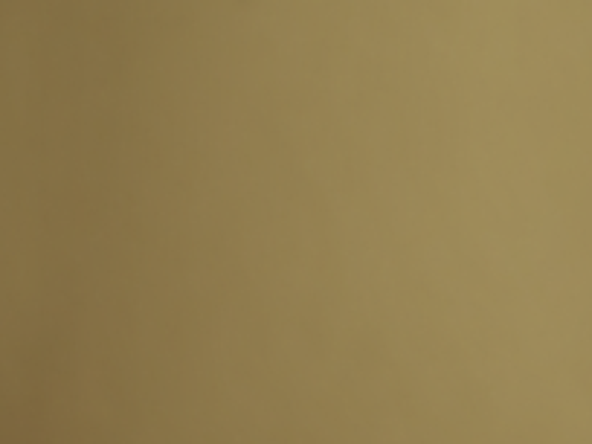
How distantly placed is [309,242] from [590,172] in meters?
0.019

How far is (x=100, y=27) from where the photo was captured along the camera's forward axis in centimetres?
10.8

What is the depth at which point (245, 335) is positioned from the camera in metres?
0.109

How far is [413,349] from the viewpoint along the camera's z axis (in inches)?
4.31

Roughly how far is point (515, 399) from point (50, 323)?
0.102 ft

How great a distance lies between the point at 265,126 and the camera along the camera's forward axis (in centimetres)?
10.8

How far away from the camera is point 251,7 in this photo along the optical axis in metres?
0.108

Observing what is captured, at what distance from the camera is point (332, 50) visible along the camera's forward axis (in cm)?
10.8

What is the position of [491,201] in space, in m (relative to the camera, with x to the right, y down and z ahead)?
(0.013, -0.001, 0.109)

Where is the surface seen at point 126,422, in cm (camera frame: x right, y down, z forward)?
(-1.1, 1.3, 11.0)

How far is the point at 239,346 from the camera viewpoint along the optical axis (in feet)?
0.359

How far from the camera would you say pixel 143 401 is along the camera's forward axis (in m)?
0.110

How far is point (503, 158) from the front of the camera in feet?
0.357

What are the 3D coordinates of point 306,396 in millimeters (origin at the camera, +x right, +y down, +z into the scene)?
(1, 12, 110)
